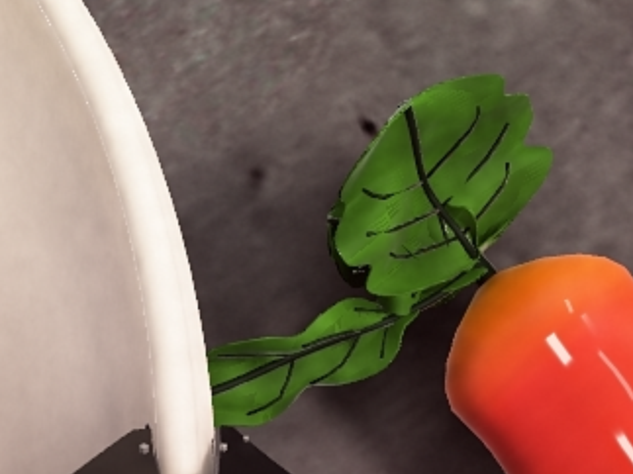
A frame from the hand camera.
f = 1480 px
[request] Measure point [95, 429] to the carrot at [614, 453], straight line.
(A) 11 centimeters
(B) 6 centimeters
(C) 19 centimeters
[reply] (A) 11 centimeters
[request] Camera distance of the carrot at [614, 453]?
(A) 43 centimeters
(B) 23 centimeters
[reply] (B) 23 centimeters
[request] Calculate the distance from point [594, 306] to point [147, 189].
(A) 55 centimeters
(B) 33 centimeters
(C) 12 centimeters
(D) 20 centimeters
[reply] (C) 12 centimeters
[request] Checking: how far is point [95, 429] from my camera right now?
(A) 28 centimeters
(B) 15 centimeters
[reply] (B) 15 centimeters
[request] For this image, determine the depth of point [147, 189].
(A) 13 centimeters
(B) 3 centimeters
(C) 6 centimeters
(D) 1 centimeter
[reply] (A) 13 centimeters
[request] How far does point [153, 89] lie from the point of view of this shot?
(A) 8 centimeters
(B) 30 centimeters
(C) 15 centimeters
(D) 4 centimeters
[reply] (B) 30 centimeters
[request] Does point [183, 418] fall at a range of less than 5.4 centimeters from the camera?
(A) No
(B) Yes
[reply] (A) No
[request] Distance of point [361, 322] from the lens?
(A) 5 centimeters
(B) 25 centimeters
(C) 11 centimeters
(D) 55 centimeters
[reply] (B) 25 centimeters
